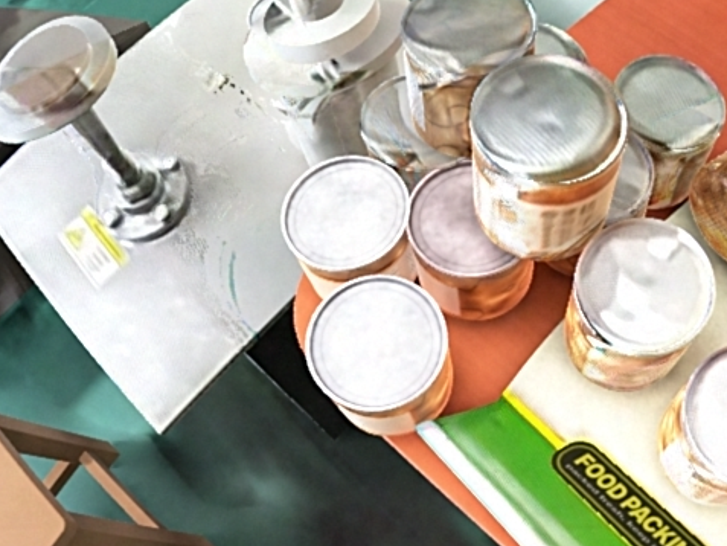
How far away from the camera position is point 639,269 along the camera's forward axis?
1.230ft

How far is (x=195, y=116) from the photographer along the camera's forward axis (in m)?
0.79

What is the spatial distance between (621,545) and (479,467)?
0.10 meters

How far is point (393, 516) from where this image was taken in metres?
1.14

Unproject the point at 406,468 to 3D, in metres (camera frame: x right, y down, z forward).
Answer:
(0.070, 0.333, 1.168)

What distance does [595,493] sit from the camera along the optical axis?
1.317 ft

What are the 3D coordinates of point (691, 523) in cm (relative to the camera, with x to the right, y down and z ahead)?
(20.0, 15.4, 38.1)

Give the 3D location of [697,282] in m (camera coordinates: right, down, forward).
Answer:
(0.188, 0.004, 0.367)

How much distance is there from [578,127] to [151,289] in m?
0.49

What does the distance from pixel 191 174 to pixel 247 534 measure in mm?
692

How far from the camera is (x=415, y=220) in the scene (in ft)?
1.45

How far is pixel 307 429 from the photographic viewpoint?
122.9 cm

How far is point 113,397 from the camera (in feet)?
4.34

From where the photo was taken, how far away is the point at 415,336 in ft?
1.34

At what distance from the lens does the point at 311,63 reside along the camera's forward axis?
1.855ft

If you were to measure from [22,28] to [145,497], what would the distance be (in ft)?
3.28
